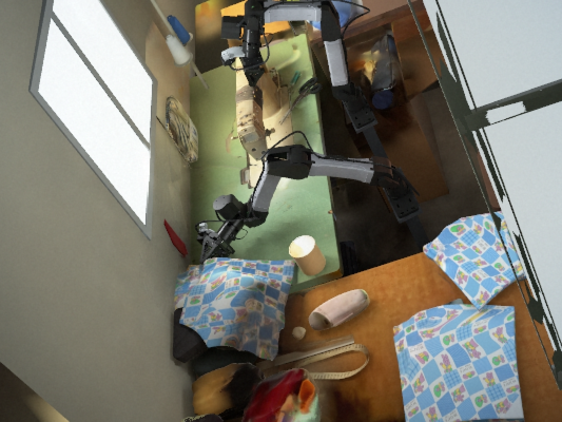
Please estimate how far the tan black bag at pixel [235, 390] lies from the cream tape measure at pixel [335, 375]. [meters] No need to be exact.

0.3 metres

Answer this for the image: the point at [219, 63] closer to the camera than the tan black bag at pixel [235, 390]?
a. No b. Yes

a.

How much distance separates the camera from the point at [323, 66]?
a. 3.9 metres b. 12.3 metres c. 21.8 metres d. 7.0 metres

a.

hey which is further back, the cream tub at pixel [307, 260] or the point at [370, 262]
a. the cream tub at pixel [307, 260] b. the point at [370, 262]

b.

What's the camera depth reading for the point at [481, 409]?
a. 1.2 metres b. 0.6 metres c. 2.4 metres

c.

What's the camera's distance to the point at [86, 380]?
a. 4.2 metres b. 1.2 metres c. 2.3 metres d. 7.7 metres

c.

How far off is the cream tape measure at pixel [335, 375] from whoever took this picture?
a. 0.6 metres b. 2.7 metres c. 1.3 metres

b.

